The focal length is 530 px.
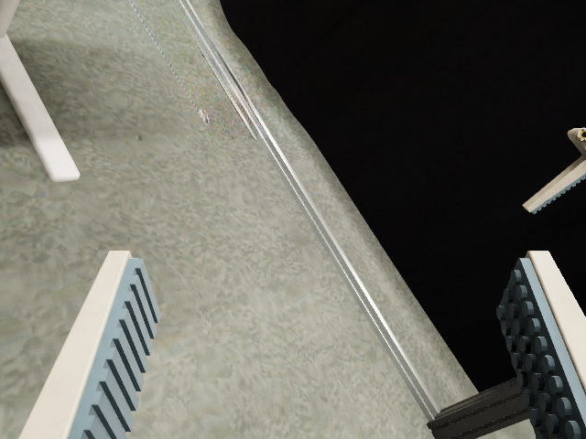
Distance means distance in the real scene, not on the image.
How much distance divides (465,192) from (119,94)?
3.149ft

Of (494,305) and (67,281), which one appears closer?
(67,281)

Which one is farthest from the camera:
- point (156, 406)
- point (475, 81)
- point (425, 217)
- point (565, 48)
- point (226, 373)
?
point (425, 217)

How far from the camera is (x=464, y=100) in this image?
4.729 feet

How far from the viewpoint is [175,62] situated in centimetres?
160.4

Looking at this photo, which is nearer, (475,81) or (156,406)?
(156,406)

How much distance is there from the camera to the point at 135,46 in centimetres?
152.1

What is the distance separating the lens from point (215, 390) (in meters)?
1.060

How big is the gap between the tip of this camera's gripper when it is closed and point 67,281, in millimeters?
971

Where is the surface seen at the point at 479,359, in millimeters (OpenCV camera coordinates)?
(540, 407, 1514)

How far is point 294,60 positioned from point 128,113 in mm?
603

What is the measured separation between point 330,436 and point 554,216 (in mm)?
776

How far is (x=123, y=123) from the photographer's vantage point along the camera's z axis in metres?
1.315

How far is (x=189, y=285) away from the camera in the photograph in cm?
116.5

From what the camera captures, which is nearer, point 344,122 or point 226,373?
point 226,373

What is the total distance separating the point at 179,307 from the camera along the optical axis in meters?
1.116

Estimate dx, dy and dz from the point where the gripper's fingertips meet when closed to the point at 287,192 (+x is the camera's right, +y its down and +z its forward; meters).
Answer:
(-0.023, -0.087, 1.478)

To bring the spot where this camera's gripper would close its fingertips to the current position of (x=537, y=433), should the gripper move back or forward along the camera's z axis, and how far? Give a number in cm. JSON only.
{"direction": "back", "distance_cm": 2.8}

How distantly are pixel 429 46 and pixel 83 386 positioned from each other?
1.541 metres

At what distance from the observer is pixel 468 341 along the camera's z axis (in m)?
1.523

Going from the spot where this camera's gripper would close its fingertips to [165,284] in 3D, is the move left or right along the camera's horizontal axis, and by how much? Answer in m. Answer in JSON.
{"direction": "left", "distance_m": 0.278}

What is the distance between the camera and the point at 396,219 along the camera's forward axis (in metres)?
1.599

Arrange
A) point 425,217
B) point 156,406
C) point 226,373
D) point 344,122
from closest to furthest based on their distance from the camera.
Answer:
point 156,406 → point 226,373 → point 425,217 → point 344,122

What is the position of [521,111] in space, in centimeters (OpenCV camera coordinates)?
(58.5, -27.8, 133.4)

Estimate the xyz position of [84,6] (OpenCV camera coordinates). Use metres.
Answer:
(-0.573, -0.587, 1.475)

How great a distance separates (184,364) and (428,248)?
2.691ft

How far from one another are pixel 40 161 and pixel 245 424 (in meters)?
0.680
